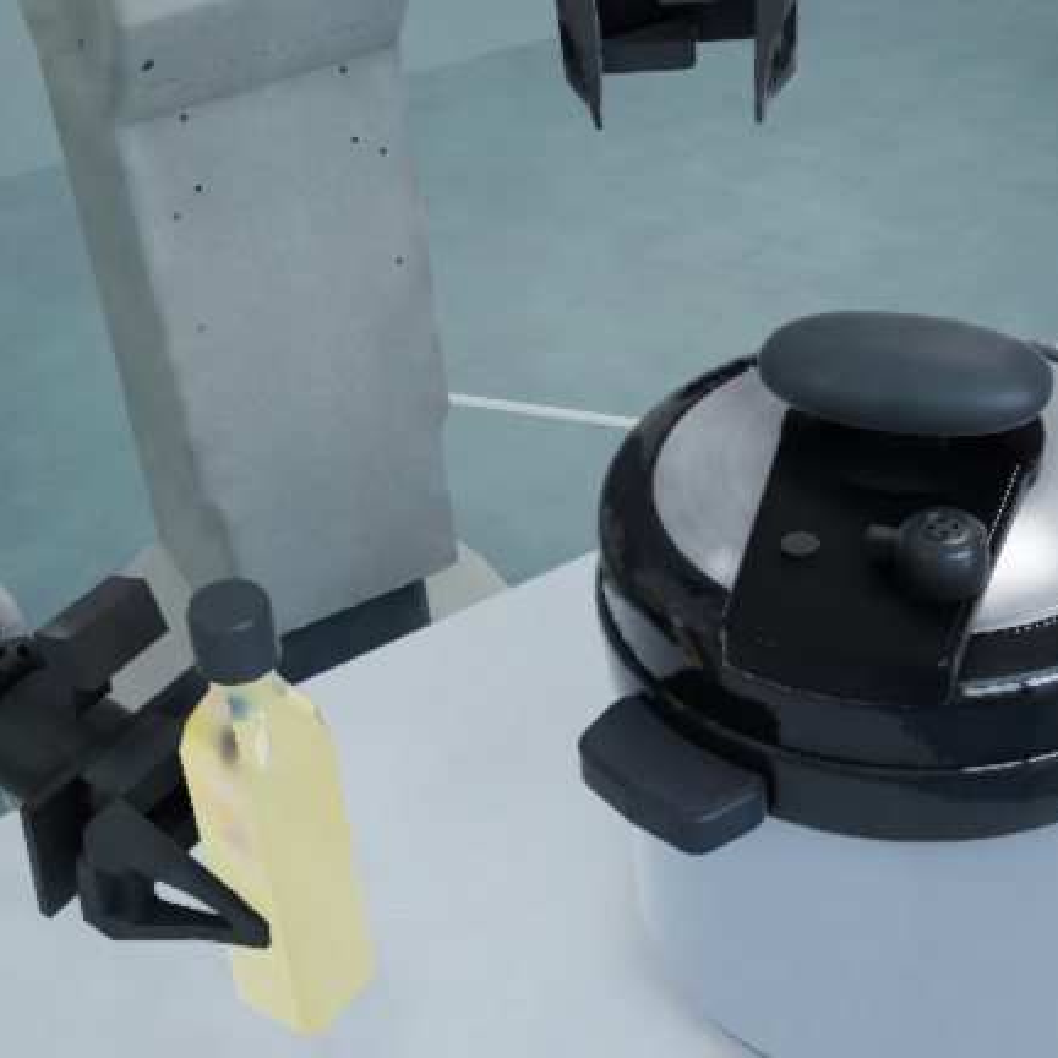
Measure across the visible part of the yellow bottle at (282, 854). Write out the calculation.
Physical span ≈ 5.4 cm
Endpoints: (212, 871), (350, 838)
Span in the image = √((350 − 212)² + (871 − 838)²) = 142 px
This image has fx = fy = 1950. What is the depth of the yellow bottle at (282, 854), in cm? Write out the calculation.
Depth = focal length × physical span ÷ span in the image = 1950 × 5.4 ÷ 142 = 74.2 cm
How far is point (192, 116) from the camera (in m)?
1.123
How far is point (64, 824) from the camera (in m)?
0.778
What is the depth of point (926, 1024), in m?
0.786
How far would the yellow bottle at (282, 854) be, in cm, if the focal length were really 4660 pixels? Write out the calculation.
Depth = focal length × physical span ÷ span in the image = 4660 × 5.4 ÷ 142 = 177.2 cm
